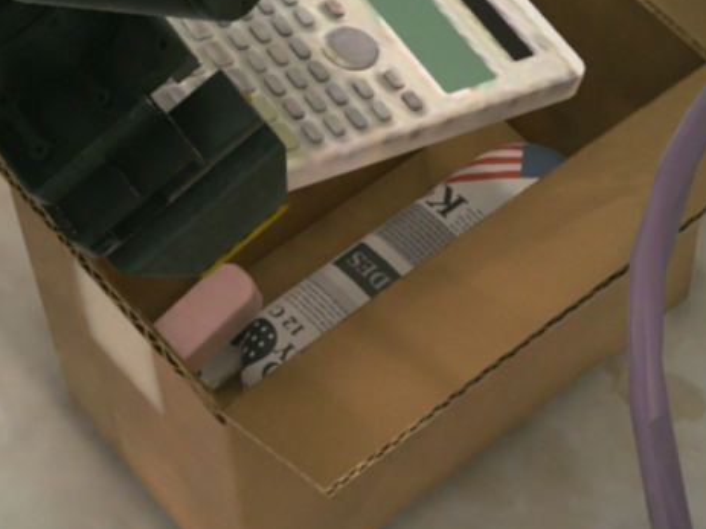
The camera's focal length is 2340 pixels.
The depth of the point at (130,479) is 952 millimetres.
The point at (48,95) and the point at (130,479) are 326 millimetres apart.
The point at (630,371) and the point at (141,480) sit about 589 millimetres from each other.
